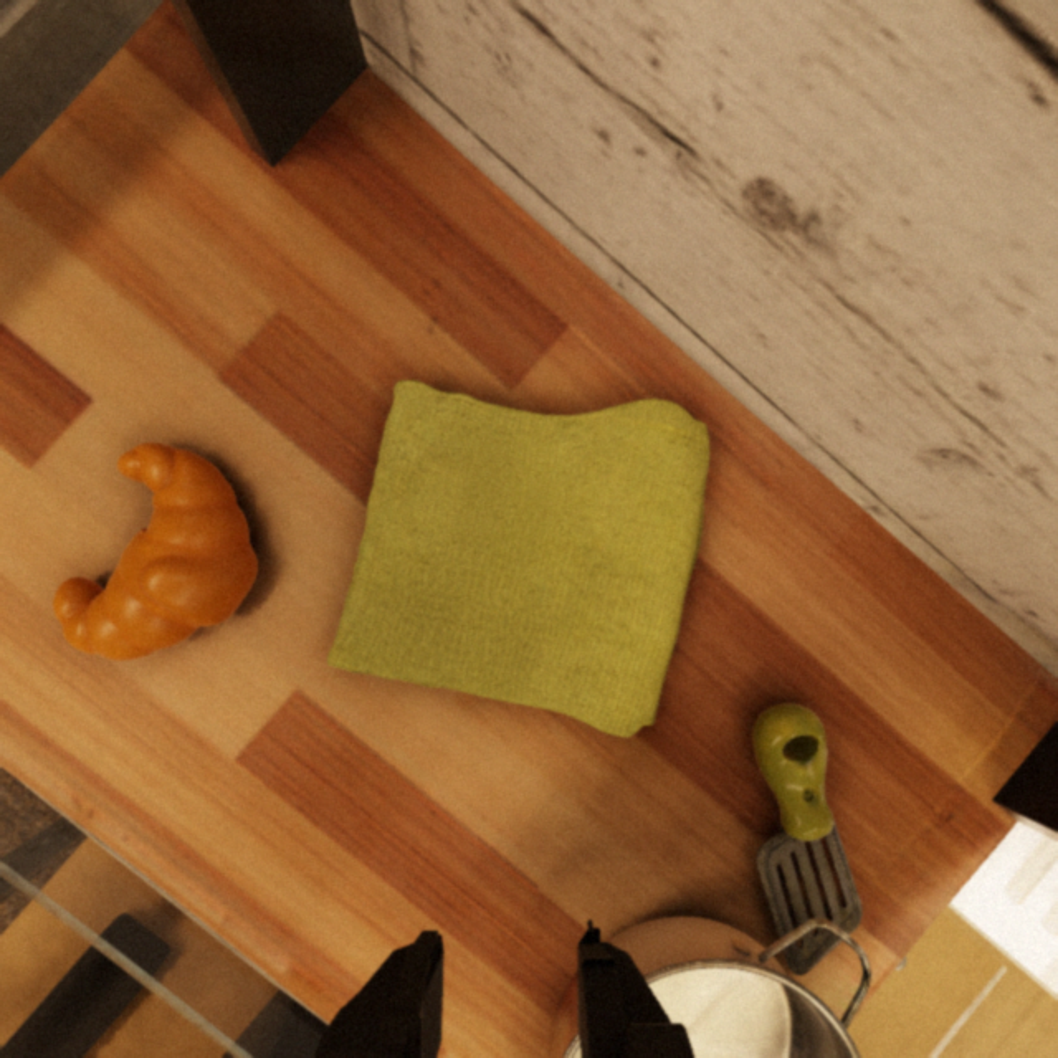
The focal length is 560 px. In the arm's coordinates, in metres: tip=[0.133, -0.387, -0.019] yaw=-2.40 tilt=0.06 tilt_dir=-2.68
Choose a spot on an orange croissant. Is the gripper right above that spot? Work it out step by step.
Orange croissant: pixel (190, 536)
Going straight down, the gripper lands at: (506, 844)
Error right in the picture ≈ -0.089 m
Error up in the picture ≈ 0.102 m
Picture right, in the arm's axes = (cos(yaw), sin(yaw)) = (cos(-2.40), sin(-2.40)) = (-0.737, -0.675)
Picture up, in the arm's axes = (-sin(yaw), cos(yaw)) = (0.675, -0.737)
Move = error right · picture right + error up · picture up = -0.089 · (-0.737, -0.675) + 0.102 · (0.675, -0.737) = (0.134, -0.015) m
New position = tip + move = (0.133, -0.387) + (0.134, -0.015) = (0.267, -0.402) m
Length of the move = √(0.134² + (-0.015)²) = 0.135 m
Lined up (within 0.02 m)? 0.135 ≥ 0.02, so no
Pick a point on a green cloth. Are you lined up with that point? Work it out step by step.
Green cloth: pixel (470, 523)
Going straight down, the gripper lands at: (506, 844)
Error right in the picture ≈ -0.011 m
Error up in the picture ≈ 0.106 m
Picture right, in the arm's axes = (cos(yaw), sin(yaw)) = (cos(-2.40), sin(-2.40)) = (-0.737, -0.675)
Picture up, in the arm's axes = (-sin(yaw), cos(yaw)) = (0.675, -0.737)
Move = error right · picture right + error up · picture up = -0.011 · (-0.737, -0.675) + 0.106 · (0.675, -0.737) = (0.080, -0.071) m
New position = tip + move = (0.133, -0.387) + (0.080, -0.071) = (0.213, -0.458) m
Length of the move = √(0.080² + (-0.071)²) = 0.107 m
Lined up (within 0.02 m)? 0.107 ≥ 0.02, so no
